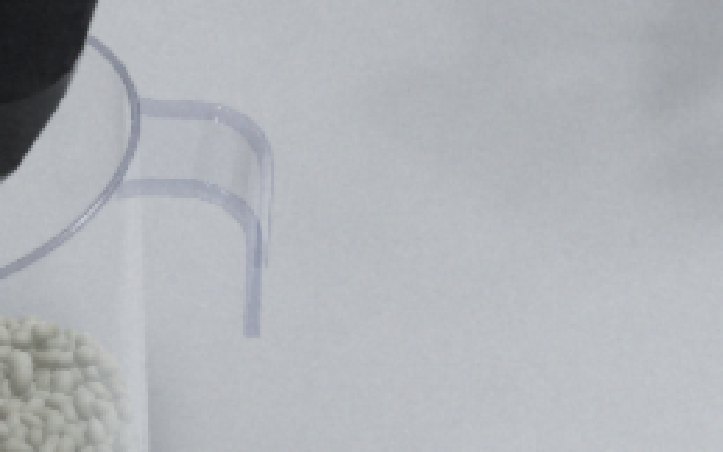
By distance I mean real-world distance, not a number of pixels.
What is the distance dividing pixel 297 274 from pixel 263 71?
7.4 cm

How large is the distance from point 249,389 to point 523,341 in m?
0.053

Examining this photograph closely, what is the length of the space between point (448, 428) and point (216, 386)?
0.043 m

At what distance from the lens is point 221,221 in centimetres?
29.3

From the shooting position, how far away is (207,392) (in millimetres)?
255

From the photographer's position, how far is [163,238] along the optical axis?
0.289m

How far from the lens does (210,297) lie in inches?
10.83

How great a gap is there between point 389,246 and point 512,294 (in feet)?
0.091

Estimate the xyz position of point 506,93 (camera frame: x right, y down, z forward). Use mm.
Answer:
(34, -31, 331)

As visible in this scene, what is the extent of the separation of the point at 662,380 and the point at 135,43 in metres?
0.159

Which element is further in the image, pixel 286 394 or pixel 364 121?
pixel 364 121

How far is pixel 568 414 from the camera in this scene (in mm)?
253

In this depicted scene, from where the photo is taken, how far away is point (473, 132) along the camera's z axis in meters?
0.319

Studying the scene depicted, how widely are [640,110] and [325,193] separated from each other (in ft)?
0.258

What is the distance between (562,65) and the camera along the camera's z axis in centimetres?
34.0

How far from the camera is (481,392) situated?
257 millimetres

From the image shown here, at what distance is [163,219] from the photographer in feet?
0.963

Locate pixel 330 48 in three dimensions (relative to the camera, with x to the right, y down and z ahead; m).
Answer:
(-0.008, -0.044, 0.345)

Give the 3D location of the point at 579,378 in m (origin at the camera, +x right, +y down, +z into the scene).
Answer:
(0.040, 0.028, 0.260)
